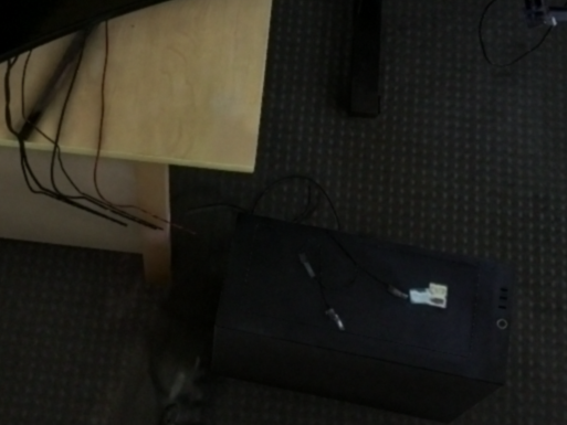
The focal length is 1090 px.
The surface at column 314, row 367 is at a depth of 218 cm.
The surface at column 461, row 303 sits 208 cm from the camera.
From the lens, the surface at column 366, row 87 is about 265 cm away.
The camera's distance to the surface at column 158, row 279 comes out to 249 cm.
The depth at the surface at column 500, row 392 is 250 cm.
